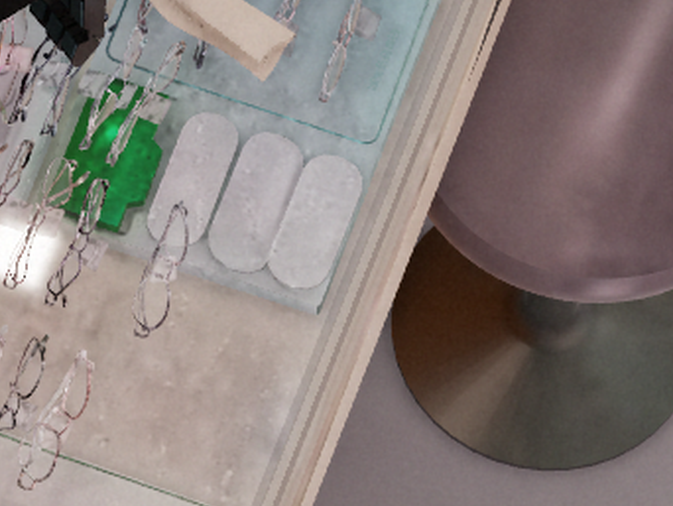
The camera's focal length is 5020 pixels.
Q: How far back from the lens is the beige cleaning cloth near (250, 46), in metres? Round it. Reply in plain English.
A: The beige cleaning cloth near (250, 46) sits about 4.6 metres away.
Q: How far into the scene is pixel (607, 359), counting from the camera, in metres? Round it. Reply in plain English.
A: I'd say 5.5 metres.
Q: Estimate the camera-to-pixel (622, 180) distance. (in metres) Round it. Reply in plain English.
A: Roughly 5.0 metres.
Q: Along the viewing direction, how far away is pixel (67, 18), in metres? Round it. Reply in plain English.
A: 4.5 metres, roughly.
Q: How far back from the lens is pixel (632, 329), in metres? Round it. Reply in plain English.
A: Maybe 5.5 metres.
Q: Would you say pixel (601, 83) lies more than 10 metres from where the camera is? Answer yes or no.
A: no
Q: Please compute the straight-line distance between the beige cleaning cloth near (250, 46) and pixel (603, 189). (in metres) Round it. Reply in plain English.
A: Looks like 0.5 metres.
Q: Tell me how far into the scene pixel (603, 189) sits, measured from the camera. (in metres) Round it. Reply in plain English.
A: It's roughly 5.0 metres from the lens.
